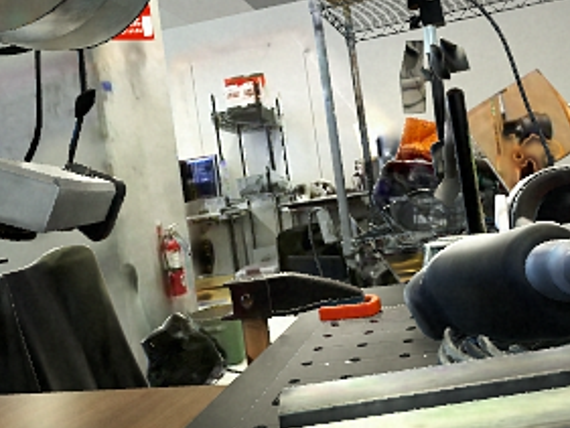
1. Depth to the dark grey cylinder @ <463, 287>, please. (Unit: inches) Just the number.
9.9
2. depth check: the point at <13, 280> beyond the point at <15, 236>? True or false?
true
3. Looking at this photo, what's the depth of the point at <477, 404>? (Unit: inches) Just the number.
4.3
4. What's the camera depth reading for the point at <94, 207>? (Unit: inches) Just the number.
11.1
5. which one closer to camera, the point at <216, 420> or the point at <398, 382>?
point at <398, 382>
